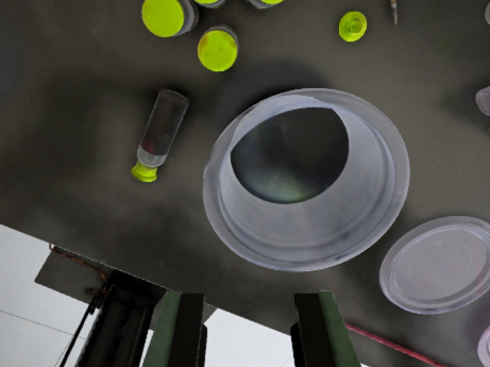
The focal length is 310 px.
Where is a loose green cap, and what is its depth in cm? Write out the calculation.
Pixel: (349, 31)
Edge pixels: (338, 26), (366, 26)
Size in the image = 366 - 338 = 28 px
Real size ≈ 1.6 cm
Depth = focal length · real size / size in the image = 310 · 1.6 / 28 = 17.7 cm
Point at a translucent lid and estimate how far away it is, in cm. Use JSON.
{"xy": [414, 272], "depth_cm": 25.8}
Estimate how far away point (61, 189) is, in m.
0.217
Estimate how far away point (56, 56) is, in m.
0.183
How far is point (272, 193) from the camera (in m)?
0.213
